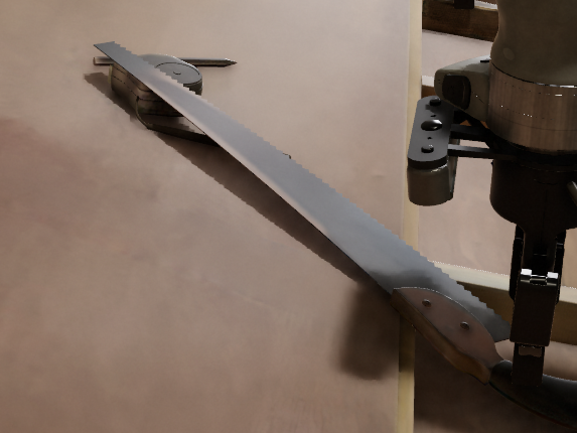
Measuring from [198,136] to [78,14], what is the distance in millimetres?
262

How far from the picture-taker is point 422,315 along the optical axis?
137.5 cm

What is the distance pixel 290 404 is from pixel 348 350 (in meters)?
0.088

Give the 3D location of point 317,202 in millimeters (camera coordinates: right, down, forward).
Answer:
(23, -11, 1477)

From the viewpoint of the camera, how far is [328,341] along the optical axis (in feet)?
4.399

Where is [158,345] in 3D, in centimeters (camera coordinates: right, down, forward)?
(-9.0, 9.0, 129.8)

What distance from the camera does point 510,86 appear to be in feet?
4.019

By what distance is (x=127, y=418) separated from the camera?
3.994 feet

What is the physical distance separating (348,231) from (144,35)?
1.295 ft

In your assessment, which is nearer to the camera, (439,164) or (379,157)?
(439,164)

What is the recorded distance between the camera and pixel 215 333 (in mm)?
1324

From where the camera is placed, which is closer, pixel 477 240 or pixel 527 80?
pixel 527 80

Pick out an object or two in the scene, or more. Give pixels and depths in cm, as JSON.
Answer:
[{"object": "hand saw", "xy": [464, 322], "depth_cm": 138.4}, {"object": "dark pencil", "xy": [204, 62], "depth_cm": 171.3}]

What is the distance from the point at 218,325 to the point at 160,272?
76mm

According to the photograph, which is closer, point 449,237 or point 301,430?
point 301,430

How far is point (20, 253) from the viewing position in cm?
137.4

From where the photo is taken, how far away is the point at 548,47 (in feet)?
3.947

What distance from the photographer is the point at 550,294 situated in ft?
4.086
